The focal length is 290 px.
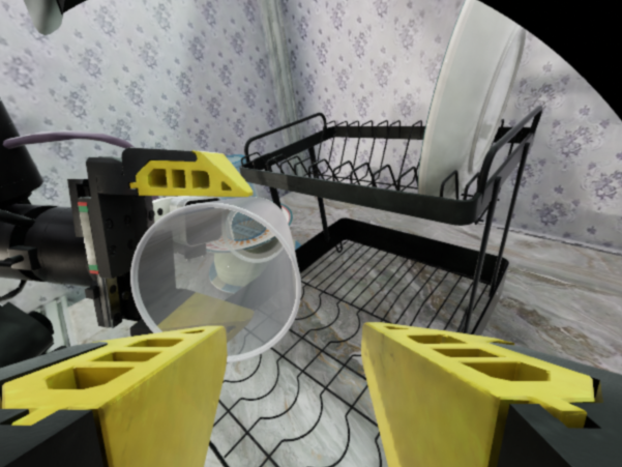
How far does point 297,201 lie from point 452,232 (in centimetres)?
42.2

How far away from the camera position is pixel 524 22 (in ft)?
0.043

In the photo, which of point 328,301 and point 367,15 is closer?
point 328,301

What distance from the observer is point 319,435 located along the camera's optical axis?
0.314 m

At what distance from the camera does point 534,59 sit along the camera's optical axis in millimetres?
493

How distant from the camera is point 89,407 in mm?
32

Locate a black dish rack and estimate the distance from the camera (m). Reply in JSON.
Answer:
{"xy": [433, 255], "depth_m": 0.490}

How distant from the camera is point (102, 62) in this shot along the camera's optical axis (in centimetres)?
55.6

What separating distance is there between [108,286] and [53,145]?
55.8cm

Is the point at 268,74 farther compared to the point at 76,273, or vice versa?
the point at 268,74

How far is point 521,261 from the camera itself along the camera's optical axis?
516 millimetres

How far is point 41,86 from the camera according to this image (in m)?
0.501

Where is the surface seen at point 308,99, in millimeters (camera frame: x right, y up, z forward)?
(-14, 383, 847)

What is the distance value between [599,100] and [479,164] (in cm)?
34.4

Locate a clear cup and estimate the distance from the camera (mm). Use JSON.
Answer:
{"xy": [255, 266], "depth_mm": 261}

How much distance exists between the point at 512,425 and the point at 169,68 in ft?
2.645

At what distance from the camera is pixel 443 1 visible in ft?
1.763

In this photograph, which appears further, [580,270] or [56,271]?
[580,270]

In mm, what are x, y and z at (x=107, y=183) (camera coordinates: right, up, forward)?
(-113, 27, 151)
